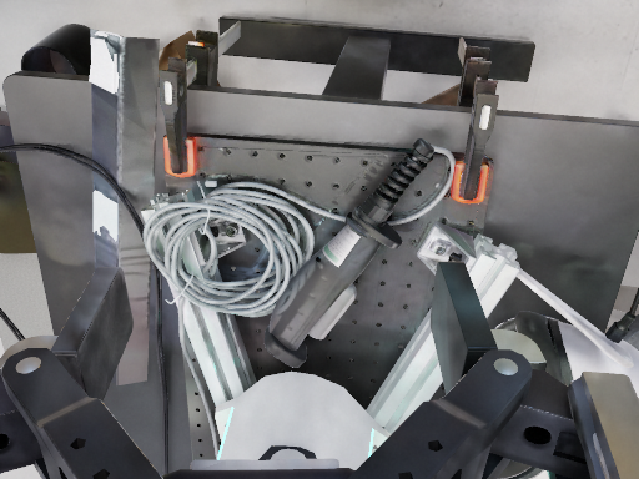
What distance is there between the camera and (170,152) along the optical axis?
1.819ft

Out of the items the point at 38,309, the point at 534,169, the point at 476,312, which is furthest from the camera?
the point at 38,309

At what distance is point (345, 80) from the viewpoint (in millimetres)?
878

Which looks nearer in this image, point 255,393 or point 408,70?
point 255,393

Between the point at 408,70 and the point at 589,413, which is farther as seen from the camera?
the point at 408,70

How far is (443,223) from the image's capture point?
1.901 ft

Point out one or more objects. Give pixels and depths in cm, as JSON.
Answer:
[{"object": "coiled grey cable", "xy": [220, 299], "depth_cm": 59.9}]

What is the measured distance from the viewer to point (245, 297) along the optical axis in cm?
61.3

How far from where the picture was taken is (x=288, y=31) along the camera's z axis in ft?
3.798

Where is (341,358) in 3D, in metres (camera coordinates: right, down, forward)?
(0.023, 0.128, 0.672)

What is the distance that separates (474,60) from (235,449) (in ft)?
1.395

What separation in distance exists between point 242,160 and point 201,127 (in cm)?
4.9

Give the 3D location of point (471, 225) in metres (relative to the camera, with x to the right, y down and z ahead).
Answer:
(0.139, -0.013, 0.576)

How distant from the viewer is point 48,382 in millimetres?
126

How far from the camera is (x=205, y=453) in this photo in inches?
30.44

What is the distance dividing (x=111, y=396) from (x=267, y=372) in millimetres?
212

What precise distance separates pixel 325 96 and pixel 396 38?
2.097ft

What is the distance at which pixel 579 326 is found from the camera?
520mm
